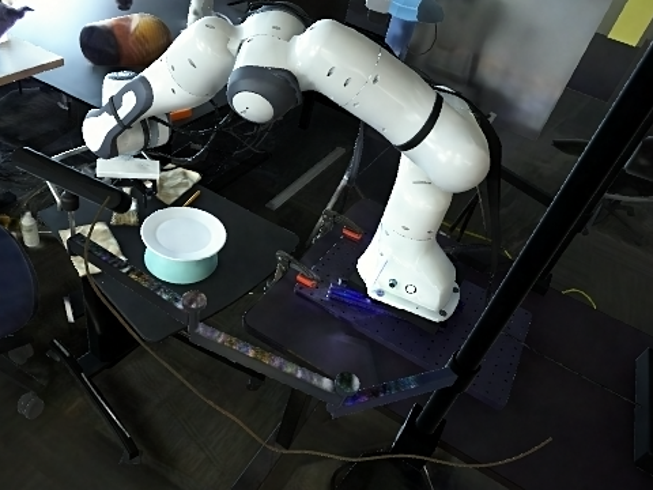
Question: The point at <10, 350>: more than 300 cm from the lens or not? True or false?
Answer: false

Question: Camera-wise, the multicolored rounded cylinder at <101, 42> or the white plate at <196, 232>, which is closer?
Answer: white plate

Question: What depth would a depth sensor at the camera report for the point at <159, 46> in centimetres?
Answer: 226.2

Question: Depth estimate for the point at <191, 241>, please. Answer in centimetres.
Answer: 119.4

Question: Between the point at <106, 116> and the point at <467, 180>, which is further from where the shot was taken?
Answer: point at <106, 116>

Question: How far are the multicolored rounded cylinder at <101, 42> and the point at <159, 46> from each other in centimetres?
Answer: 23.8

Question: the depth at the point at <143, 161> in centimetres?
Answer: 117.5

